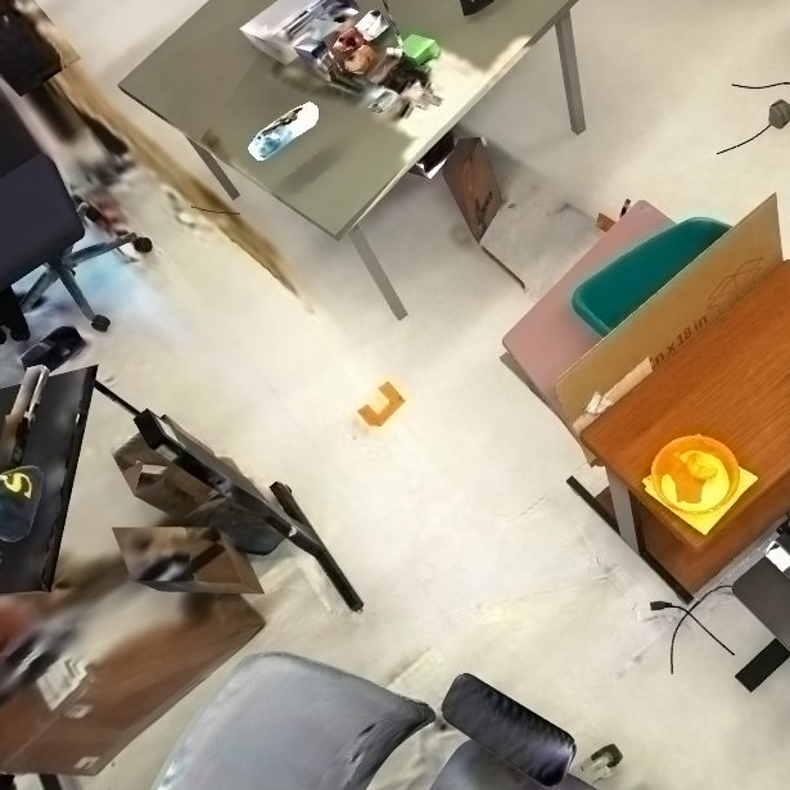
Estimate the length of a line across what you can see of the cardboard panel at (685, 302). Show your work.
Real span ≈ 60.6 cm
Endpoints: (571, 426), (777, 204)
Span in pixels = √((777 − 571)² + (426 − 204)²) = 303 px
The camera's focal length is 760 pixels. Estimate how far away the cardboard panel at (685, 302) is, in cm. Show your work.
Depth = focal length × real span / span in pixels = 760 × 60.6 / 303 = 152.0 cm
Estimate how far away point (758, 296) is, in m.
1.617
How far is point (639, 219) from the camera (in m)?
1.934
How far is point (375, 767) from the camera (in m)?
1.610
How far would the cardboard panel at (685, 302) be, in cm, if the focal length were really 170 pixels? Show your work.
Depth = focal length × real span / span in pixels = 170 × 60.6 / 303 = 34.0 cm
